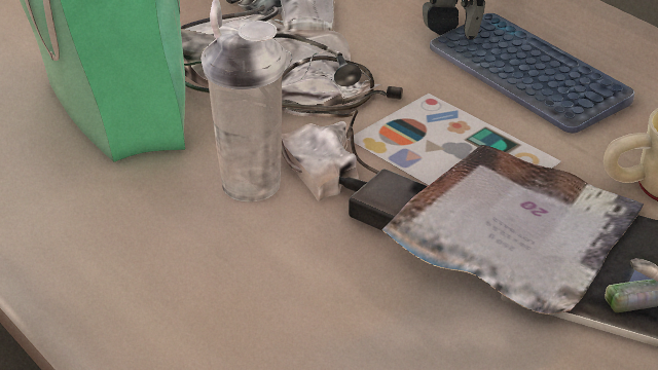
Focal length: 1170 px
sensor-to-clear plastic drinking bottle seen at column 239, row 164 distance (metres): 1.4
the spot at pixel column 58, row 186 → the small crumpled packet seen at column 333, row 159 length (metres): 0.3
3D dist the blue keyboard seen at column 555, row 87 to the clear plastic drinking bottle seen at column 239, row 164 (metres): 0.5
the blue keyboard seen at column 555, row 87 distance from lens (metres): 1.6
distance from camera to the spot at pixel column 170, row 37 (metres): 1.4
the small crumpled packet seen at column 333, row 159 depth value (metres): 1.4
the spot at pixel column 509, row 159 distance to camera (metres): 1.4
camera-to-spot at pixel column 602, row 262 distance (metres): 1.3
